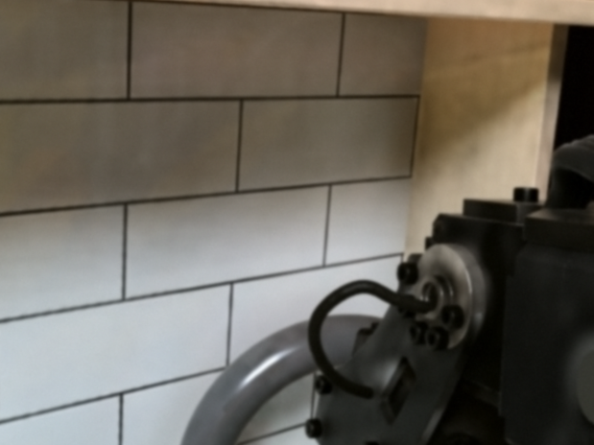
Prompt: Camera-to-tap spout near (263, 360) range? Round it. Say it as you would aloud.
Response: thirty-three centimetres

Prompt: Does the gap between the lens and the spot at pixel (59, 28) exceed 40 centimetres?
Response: no

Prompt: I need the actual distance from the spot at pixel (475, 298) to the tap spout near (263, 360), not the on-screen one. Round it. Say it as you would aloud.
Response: nineteen centimetres

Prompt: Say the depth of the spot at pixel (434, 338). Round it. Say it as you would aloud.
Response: sixteen centimetres

